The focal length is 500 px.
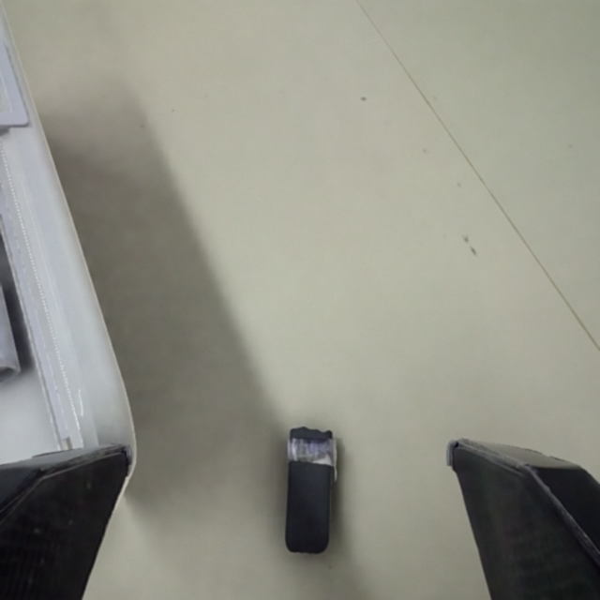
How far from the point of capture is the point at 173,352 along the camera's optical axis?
20.5cm

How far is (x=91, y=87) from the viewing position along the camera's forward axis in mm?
258

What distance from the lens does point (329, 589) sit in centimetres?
17.3

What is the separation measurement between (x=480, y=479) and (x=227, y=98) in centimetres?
22.9

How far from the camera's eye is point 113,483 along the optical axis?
8.2cm

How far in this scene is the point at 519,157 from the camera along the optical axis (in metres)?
0.23

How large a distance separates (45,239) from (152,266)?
10.9 centimetres

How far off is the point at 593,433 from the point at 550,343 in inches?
1.45

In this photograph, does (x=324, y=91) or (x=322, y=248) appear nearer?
(x=322, y=248)

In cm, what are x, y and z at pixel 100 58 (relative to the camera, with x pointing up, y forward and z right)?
(12.8, 26.5, -10.6)

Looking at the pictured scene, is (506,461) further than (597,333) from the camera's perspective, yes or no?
No

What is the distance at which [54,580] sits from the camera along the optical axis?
0.06 m

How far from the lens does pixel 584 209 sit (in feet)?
0.73

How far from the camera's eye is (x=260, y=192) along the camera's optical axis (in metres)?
0.23

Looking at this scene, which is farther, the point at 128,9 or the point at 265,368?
the point at 128,9

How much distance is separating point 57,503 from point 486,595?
0.16 metres

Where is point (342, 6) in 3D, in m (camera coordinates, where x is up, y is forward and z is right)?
(0.162, 0.274, 0.023)
